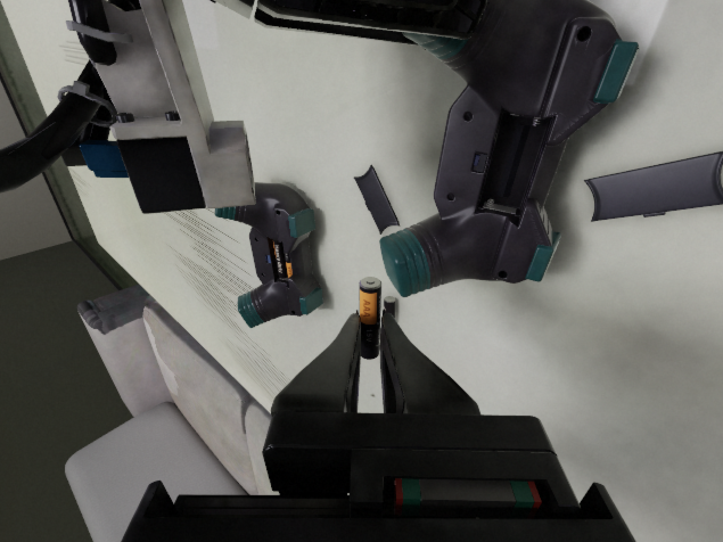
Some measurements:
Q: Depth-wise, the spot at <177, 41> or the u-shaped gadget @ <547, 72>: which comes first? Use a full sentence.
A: Of the spot at <177, 41> and the u-shaped gadget @ <547, 72>, nearest the camera position is the spot at <177, 41>.
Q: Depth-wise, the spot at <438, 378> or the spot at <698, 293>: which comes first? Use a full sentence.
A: Of the spot at <438, 378> and the spot at <698, 293>, nearest the camera position is the spot at <438, 378>.
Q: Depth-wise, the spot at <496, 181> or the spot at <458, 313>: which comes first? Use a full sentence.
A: Of the spot at <496, 181> and the spot at <458, 313>, nearest the camera position is the spot at <496, 181>.
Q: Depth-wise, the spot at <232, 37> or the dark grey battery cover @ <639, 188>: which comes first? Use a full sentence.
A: Of the spot at <232, 37> and the dark grey battery cover @ <639, 188>, nearest the camera position is the dark grey battery cover @ <639, 188>.
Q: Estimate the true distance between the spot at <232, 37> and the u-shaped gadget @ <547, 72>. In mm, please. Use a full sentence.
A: The distance from the spot at <232, 37> to the u-shaped gadget @ <547, 72> is 289 mm.
